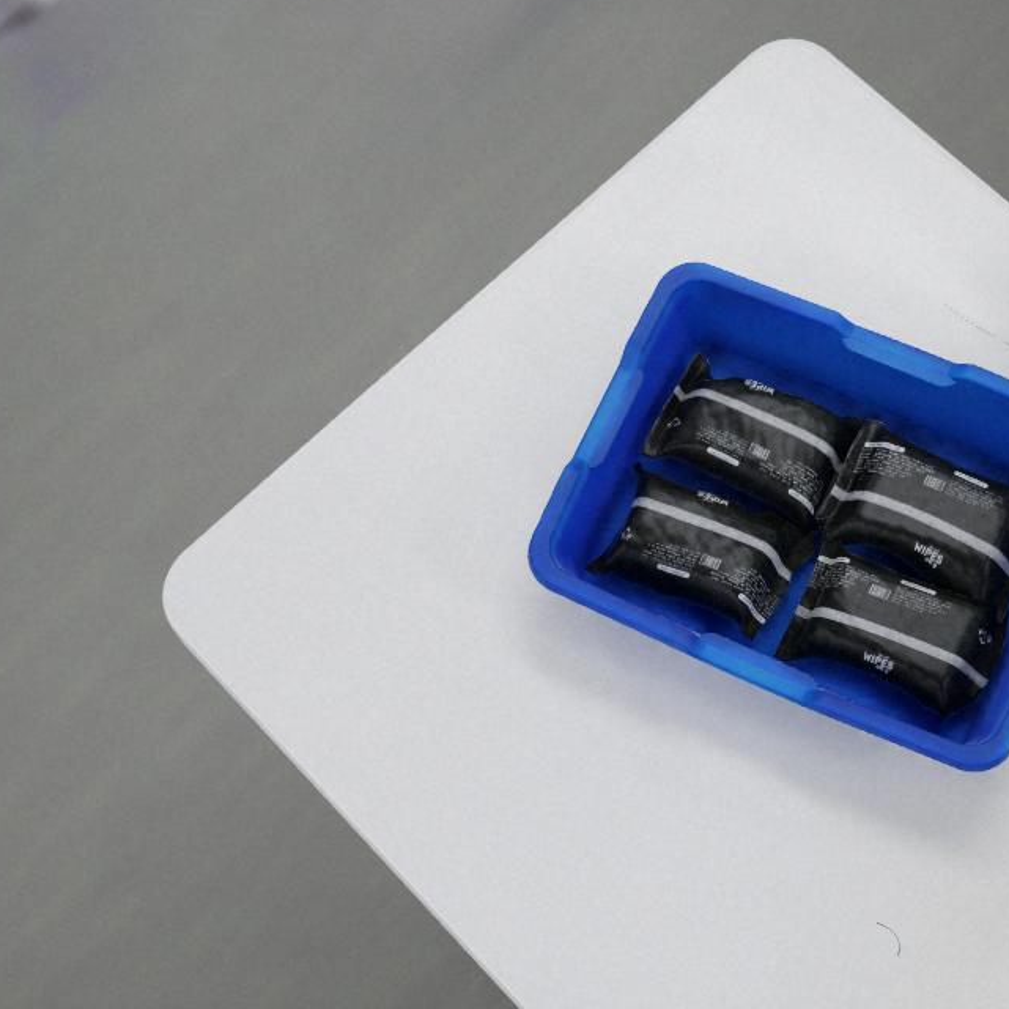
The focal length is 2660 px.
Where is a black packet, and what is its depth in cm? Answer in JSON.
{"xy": [866, 502], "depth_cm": 168.7}
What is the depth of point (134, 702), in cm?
250.6
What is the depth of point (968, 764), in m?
1.581
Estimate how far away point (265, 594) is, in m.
1.738
